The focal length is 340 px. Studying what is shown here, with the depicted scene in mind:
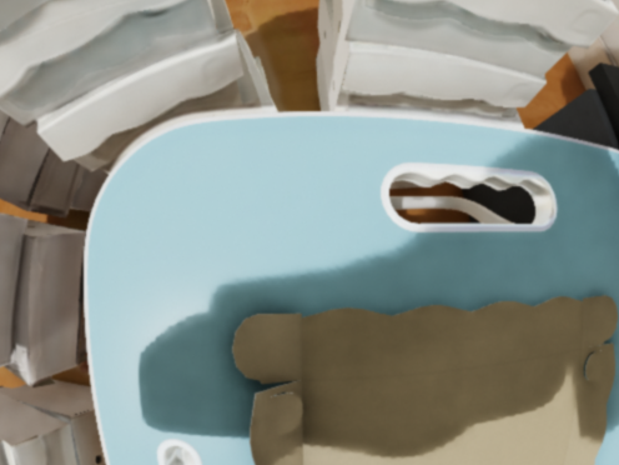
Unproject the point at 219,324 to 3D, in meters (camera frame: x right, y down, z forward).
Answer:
(-0.039, 0.039, 0.136)

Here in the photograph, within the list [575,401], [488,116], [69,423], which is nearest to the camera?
[575,401]

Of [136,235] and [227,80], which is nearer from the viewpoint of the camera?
[136,235]

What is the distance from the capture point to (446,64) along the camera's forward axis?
0.486ft

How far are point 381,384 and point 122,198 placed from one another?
147 millimetres

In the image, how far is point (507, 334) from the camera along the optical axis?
0.136 metres

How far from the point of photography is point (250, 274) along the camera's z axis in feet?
0.460

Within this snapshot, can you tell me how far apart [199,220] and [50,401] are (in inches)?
12.58

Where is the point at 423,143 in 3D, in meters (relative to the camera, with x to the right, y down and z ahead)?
(0.055, -0.044, 0.153)

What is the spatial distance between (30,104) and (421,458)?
0.848ft

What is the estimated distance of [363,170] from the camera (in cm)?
14.9

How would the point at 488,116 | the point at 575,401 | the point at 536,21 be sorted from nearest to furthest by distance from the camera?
the point at 536,21
the point at 575,401
the point at 488,116

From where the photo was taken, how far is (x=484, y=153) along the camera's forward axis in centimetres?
15.3

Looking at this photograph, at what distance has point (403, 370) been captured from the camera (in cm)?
13.3

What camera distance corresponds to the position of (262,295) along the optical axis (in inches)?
5.46

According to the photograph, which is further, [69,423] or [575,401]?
[69,423]

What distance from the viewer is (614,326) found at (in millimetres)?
133

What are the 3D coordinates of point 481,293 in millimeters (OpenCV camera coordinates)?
(81, 28, 142)

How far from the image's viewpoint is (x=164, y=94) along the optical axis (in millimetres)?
157

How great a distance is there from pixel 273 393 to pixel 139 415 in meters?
0.072

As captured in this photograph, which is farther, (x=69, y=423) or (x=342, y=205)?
(x=69, y=423)

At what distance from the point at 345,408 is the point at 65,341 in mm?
289

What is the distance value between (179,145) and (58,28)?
8.1cm
